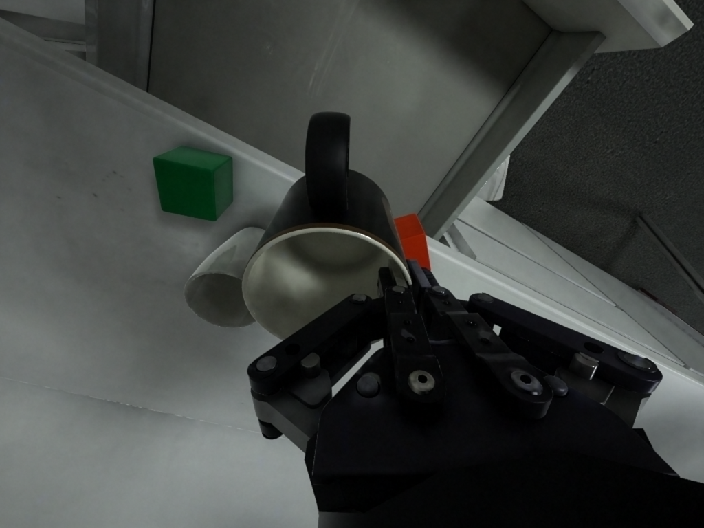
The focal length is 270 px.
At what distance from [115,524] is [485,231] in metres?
0.843

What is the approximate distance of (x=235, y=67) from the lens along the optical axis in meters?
0.388

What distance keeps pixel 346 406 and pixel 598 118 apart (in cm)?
150.0

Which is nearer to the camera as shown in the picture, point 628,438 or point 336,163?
point 628,438

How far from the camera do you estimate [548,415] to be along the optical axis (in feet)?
0.217

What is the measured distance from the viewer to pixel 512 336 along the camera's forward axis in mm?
111

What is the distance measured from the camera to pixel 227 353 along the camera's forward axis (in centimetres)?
44.7

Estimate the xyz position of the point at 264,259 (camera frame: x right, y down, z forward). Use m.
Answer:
(-0.053, -0.003, 0.164)

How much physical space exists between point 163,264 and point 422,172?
0.421 metres

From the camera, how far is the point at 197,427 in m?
0.564

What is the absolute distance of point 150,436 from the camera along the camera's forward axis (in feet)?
1.702

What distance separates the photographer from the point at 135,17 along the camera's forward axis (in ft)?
1.128

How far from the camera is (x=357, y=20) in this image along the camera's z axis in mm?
359

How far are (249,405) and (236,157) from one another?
48.8 centimetres

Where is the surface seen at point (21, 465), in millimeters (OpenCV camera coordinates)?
(-518, 315, 422)

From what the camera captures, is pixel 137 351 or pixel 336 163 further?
pixel 137 351

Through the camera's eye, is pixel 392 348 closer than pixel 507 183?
Yes

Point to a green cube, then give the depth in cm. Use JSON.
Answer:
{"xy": [192, 192], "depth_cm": 23.9}
